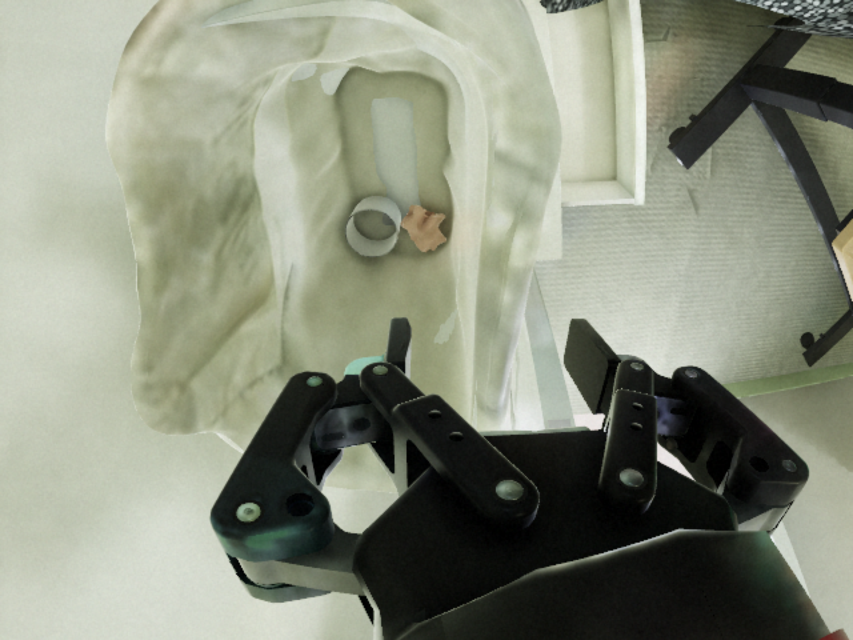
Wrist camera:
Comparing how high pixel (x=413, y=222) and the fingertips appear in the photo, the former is higher.
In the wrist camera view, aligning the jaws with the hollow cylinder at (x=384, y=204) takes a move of 2.3 in to the left and 0.3 in up.
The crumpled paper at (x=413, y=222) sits 10.2 in from the gripper's fingertips.
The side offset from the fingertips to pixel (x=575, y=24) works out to 6.2 in to the right.
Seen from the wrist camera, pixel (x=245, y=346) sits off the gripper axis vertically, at 1.7 in down.
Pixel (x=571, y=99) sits 16.1 in from the gripper's fingertips.
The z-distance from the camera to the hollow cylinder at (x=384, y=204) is 16.4 in.
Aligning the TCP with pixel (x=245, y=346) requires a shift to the left.
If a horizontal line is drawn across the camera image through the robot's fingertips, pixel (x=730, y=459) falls below it.
